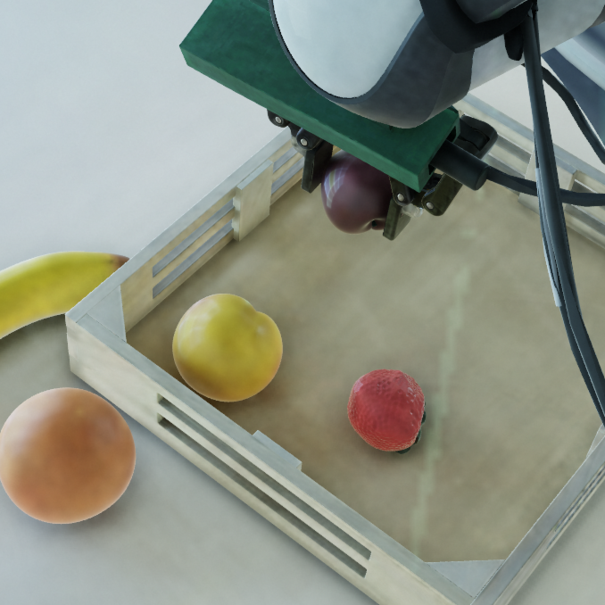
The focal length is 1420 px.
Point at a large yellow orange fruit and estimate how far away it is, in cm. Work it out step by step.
Pixel: (226, 356)
Opposite edges: (182, 317), (270, 381)
Size in pixels = sqrt((270 - 182)^2 + (381 - 317)^2) = 109 px
Physical size ≈ 6.1 cm
Distance = focal length * physical size / size in pixels = 1420 * 6.1 / 109 = 79.5 cm
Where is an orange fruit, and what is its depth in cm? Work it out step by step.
Pixel: (42, 468)
Opposite edges: (3, 486), (127, 424)
Size in pixels = sqrt((127 - 3)^2 + (486 - 424)^2) = 139 px
Physical size ≈ 7.1 cm
Distance = focal length * physical size / size in pixels = 1420 * 7.1 / 139 = 72.5 cm
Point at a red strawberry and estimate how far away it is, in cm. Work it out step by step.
Pixel: (372, 405)
Opposite edges: (375, 448), (398, 370)
Size in pixels = sqrt((398 - 375)^2 + (448 - 370)^2) = 81 px
Physical size ≈ 4.6 cm
Distance = focal length * physical size / size in pixels = 1420 * 4.6 / 81 = 80.6 cm
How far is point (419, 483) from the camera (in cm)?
79.9
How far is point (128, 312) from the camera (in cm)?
82.9
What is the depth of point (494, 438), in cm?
82.1
